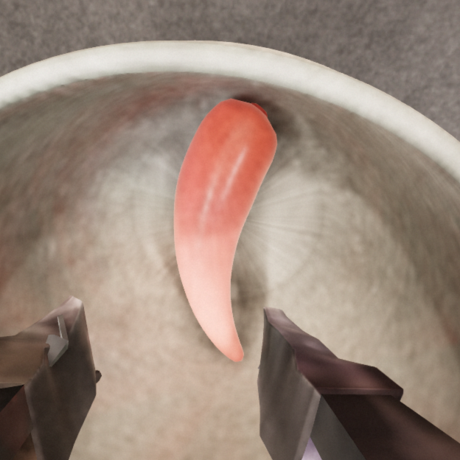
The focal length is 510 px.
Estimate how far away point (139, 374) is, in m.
0.149
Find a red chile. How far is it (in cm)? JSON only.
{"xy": [216, 171], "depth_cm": 12.0}
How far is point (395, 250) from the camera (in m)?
0.123
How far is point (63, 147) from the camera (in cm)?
11.5
